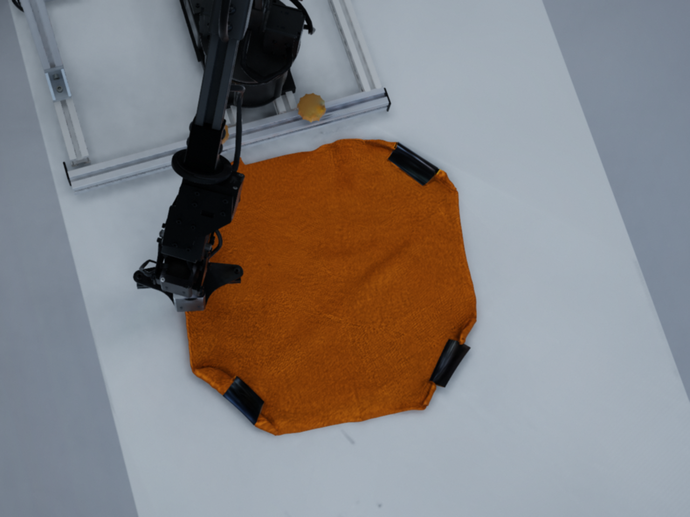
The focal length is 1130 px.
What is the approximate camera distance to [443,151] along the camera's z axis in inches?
47.50

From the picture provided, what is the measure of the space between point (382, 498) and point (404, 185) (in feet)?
1.067

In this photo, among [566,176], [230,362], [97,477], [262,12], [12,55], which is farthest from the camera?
[12,55]

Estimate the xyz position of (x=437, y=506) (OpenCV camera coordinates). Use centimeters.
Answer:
(9.1, 24.2, 110.0)

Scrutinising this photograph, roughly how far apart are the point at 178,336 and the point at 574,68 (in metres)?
1.203

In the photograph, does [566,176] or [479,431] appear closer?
[479,431]

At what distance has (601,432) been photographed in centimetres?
113.9

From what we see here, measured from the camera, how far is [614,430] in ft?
3.744

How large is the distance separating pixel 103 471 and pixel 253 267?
776 millimetres

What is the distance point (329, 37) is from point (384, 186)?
181mm

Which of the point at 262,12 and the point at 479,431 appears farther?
the point at 479,431

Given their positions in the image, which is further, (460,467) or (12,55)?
(12,55)

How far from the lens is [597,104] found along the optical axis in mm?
2061

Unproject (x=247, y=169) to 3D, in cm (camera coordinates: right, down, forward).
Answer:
(-10.2, -9.3, 117.0)

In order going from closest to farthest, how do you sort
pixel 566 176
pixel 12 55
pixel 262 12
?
pixel 262 12 < pixel 566 176 < pixel 12 55

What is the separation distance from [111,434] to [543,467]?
2.920 ft

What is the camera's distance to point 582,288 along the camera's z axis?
1180 mm

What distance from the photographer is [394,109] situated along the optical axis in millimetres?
1214

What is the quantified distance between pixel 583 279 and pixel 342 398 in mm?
287

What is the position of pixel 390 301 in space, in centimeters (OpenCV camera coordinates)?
(4.6, 4.4, 115.0)

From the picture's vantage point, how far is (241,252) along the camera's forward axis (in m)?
1.145

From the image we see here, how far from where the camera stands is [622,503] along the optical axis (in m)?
1.121

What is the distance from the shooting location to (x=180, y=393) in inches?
43.45
